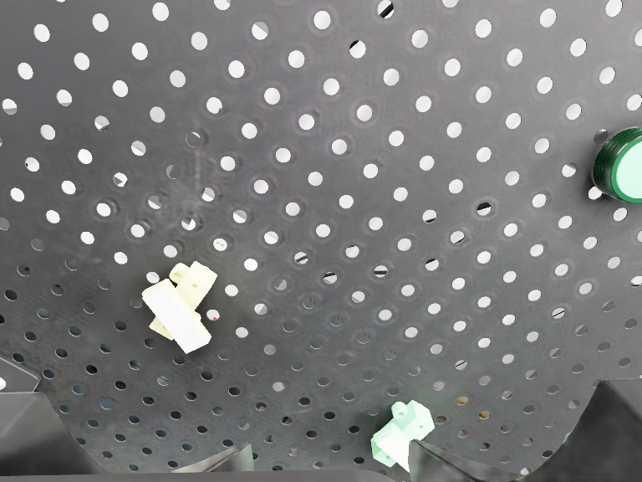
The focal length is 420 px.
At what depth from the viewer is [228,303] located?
0.19 meters

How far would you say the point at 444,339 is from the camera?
200mm

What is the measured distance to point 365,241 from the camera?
7.13 inches

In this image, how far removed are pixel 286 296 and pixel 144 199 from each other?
0.241ft

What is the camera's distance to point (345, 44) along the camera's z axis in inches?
6.01

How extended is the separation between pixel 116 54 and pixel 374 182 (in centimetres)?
10.8

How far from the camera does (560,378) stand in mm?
210

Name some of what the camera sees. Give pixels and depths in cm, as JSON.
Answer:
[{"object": "green white block", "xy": [394, 439], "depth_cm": 20.0}, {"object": "yellow white block", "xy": [190, 333], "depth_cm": 17.8}]

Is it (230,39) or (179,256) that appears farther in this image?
(179,256)

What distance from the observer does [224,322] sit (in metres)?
0.20

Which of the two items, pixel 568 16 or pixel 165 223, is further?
pixel 165 223

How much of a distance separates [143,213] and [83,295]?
5.2cm

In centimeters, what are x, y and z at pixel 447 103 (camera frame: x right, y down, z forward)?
(4.8, -5.2, 16.0)

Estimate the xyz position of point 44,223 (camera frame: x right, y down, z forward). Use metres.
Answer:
(-0.118, -0.008, 0.181)

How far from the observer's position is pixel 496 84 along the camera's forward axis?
15.7 centimetres

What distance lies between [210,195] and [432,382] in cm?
53.9

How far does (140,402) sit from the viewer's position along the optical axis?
0.22m
